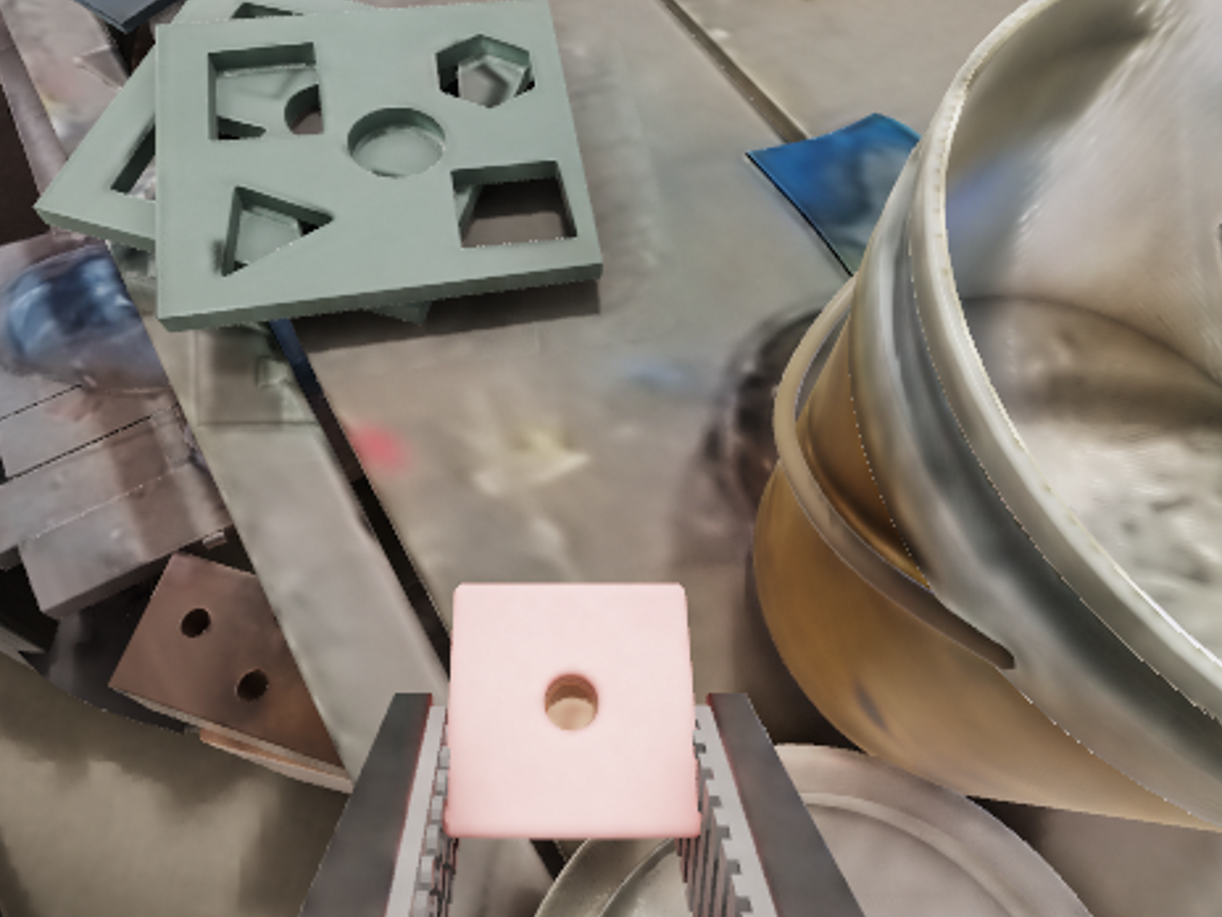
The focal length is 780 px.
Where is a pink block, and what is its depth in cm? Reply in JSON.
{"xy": [599, 757], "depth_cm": 9.1}
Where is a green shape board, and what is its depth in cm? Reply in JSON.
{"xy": [393, 230], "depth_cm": 22.0}
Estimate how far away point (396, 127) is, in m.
0.247
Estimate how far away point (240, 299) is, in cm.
20.6
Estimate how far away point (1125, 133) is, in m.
0.140
